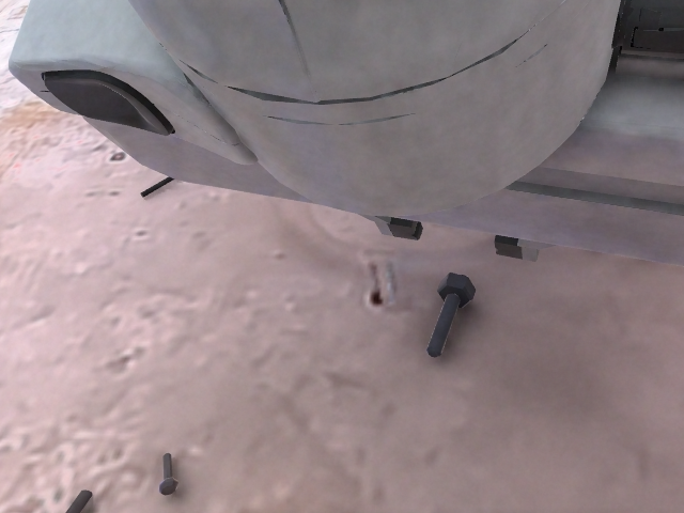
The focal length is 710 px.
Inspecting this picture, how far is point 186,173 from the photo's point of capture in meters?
0.24

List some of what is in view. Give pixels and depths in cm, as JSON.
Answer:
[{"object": "small dark screw", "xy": [169, 482], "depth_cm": 23.1}, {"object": "dark grey bolt", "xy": [455, 293], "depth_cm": 27.8}]

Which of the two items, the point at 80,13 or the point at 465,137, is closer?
the point at 465,137

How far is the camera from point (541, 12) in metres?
0.10

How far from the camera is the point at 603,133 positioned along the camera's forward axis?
0.472ft

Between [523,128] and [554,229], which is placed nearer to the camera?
[523,128]

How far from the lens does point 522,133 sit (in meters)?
0.12

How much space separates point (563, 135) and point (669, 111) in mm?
22

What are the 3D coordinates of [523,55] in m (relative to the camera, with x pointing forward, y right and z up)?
(0.104, 0.027, 0.030)

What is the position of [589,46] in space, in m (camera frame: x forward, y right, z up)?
(0.119, 0.041, 0.035)

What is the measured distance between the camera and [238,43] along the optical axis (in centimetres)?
9.8

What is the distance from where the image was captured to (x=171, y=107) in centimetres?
14.2

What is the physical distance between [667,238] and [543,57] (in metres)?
0.09

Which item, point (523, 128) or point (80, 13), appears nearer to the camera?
point (523, 128)

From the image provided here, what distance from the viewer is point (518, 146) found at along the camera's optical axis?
0.13 m

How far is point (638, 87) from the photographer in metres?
0.14

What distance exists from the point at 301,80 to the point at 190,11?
18mm
